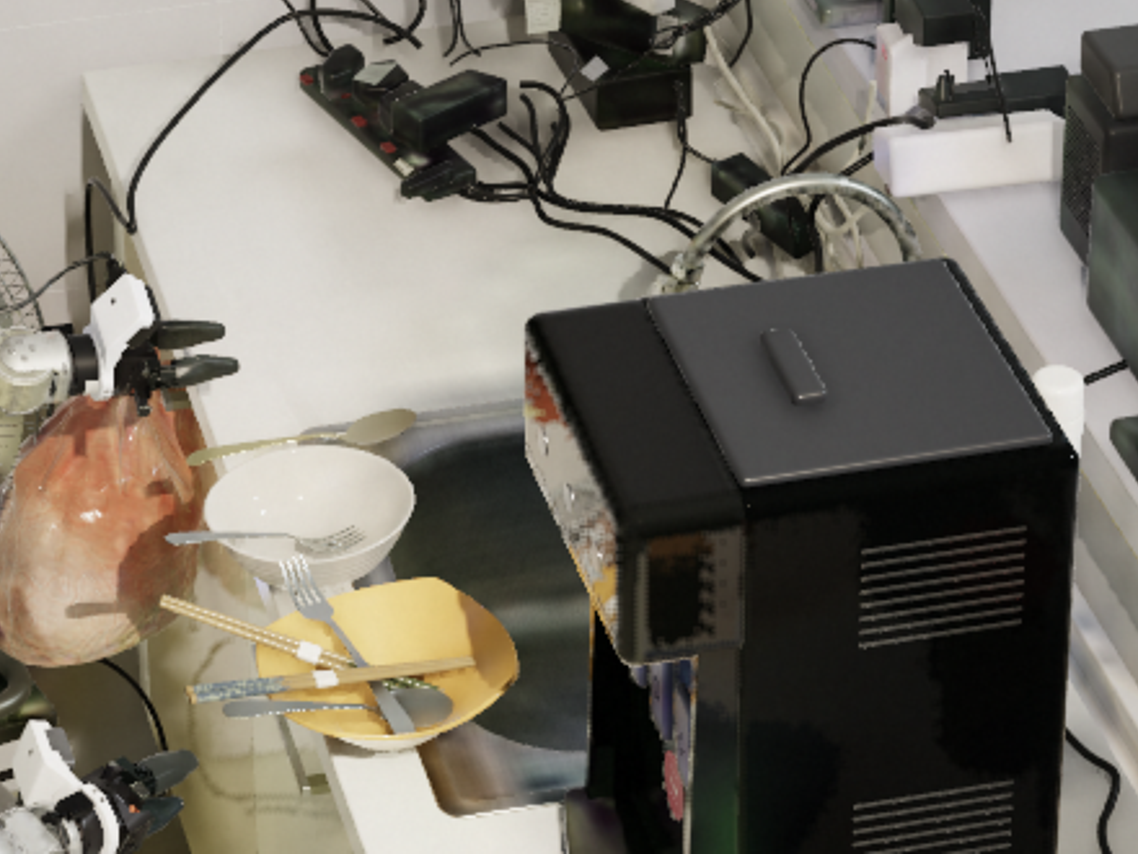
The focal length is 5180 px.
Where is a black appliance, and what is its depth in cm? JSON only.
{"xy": [740, 738], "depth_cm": 355.5}
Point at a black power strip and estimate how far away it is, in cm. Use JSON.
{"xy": [347, 97], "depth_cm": 483.5}
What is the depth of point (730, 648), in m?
3.513
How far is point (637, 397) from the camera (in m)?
3.568
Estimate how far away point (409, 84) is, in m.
4.798
